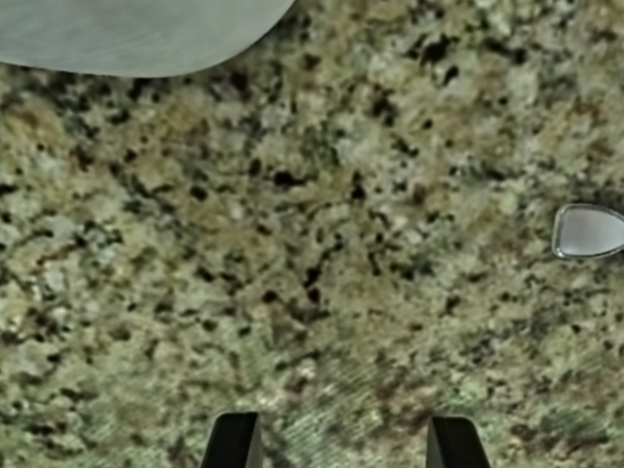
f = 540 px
### What's the depth to the keys at [597, 238]?
[A] 20.9 centimetres
[B] 10.4 centimetres
A

### Find the depth of the surface at [96, 167].
[A] 7.1 centimetres
[B] 12.2 centimetres
[C] 20.7 centimetres
C

### how far apart the keys at [597, 238] and the surface at [116, 327]
[A] 7.7 centimetres
[B] 12.3 centimetres
[C] 19.7 centimetres
C

### In the actual world, the surface at [96, 167] is how far from the surface at [191, 24]?
[A] 31.6 centimetres
[B] 18.1 centimetres
[C] 10.4 centimetres
[D] 6.0 centimetres
C

### How far is the surface at [392, 55] from where the picture was taken?
[A] 9.3 centimetres
[B] 43.4 centimetres
[C] 20.1 centimetres
C

### how far past the surface at [191, 24] is the surface at [392, 101], depth-wise
[A] 8.2 centimetres
[B] 16.1 centimetres
[C] 4.2 centimetres
[D] 31.6 centimetres
A

### Distance from camera to the surface at [116, 327]: does it exceed 30 centimetres?
[A] Yes
[B] No
B

